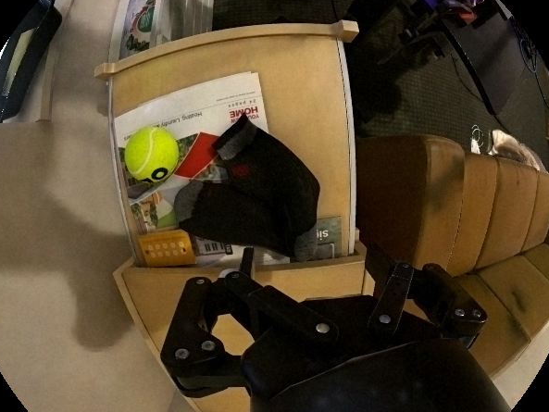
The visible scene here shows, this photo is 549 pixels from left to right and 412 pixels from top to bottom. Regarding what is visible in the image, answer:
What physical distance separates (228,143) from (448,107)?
1.343 meters

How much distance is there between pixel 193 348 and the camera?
0.198 feet

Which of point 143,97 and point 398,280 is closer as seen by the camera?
point 398,280

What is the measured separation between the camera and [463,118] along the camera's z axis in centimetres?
89.0

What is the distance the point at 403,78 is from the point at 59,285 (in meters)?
1.435

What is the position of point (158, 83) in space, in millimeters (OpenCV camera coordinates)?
(-157, -169, 234)

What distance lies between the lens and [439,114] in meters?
0.891

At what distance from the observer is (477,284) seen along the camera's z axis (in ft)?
1.914

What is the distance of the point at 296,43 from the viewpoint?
22.6 cm

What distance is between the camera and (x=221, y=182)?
0.264 metres

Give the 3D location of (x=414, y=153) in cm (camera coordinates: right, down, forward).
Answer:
(23.2, -8.9, 30.0)

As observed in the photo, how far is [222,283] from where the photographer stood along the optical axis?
0.111m

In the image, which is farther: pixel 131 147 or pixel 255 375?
pixel 131 147

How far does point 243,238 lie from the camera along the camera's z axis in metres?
0.253

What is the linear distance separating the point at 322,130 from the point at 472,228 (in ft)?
2.577

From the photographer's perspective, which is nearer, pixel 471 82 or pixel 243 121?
pixel 243 121

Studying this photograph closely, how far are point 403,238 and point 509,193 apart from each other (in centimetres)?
84.7
